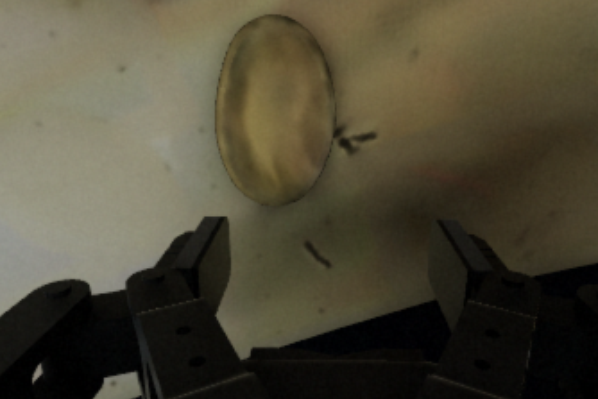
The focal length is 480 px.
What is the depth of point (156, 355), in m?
0.075
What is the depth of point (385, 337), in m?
0.227
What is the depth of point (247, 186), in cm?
19.8
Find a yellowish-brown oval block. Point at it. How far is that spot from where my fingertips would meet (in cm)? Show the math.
Where the fingertips would meet: pixel (329, 247), depth ≈ 15.3 cm
Yellowish-brown oval block: pixel (262, 88), depth ≈ 18.4 cm
Ahead = object depth − fingertip depth = 18.4 − 15.3 = 3.1 cm
Right of the fingertips ≈ -2.6 cm
Down from the fingertips ≈ -5.7 cm
Straight-line distance = √(ahead² + right² + down²) = √(3.1² + (-2.6)² + (-5.7)²) = 7.0 cm
